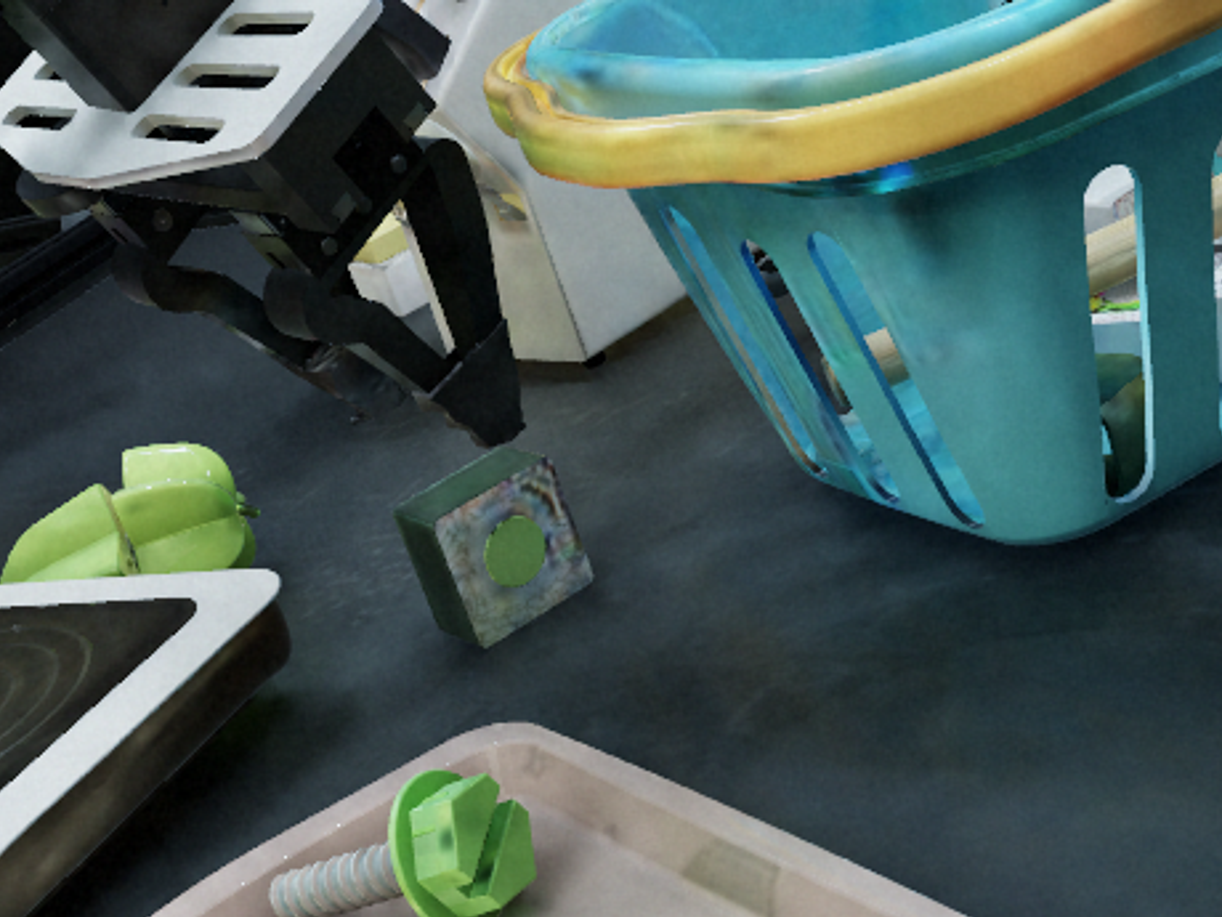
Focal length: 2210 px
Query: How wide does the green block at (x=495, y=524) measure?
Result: Roughly 4.3 centimeters.
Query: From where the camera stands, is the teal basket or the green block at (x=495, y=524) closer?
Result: I'd say the teal basket.
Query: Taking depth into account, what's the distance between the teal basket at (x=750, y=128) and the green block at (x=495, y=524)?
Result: Around 15.5 centimeters, point to point.
